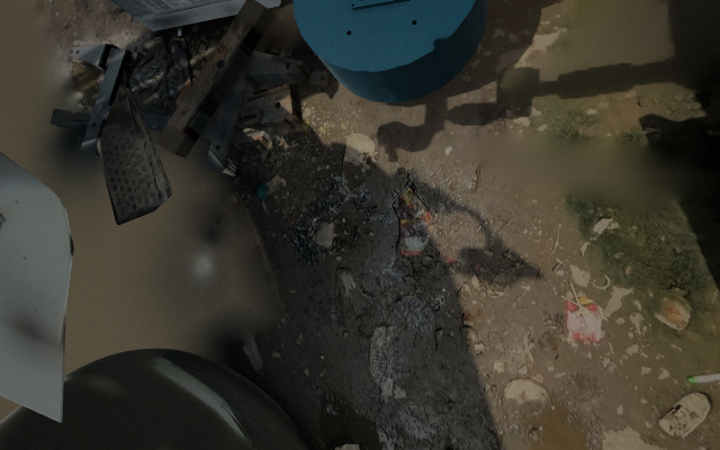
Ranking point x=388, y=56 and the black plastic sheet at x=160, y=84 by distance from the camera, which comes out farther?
the black plastic sheet at x=160, y=84

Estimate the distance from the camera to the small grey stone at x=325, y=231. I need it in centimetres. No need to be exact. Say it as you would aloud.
one hundred forty centimetres

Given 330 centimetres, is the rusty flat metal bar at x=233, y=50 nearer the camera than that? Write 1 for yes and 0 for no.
1

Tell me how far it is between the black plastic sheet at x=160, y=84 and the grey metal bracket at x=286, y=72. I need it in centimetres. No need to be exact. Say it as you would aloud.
sixty-two centimetres

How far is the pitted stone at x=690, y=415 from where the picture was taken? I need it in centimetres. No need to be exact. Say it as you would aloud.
one hundred three centimetres

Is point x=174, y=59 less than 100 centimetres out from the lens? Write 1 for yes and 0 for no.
0

